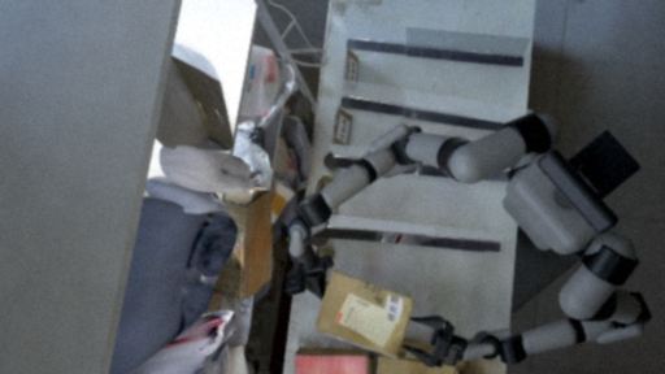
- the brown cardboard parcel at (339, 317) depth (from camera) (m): 1.65
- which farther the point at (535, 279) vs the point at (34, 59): point at (535, 279)
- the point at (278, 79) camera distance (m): 1.82
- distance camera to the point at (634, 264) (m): 1.40
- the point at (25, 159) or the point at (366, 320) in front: point at (25, 159)
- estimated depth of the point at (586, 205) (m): 1.27
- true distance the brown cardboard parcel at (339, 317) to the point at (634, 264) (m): 0.65
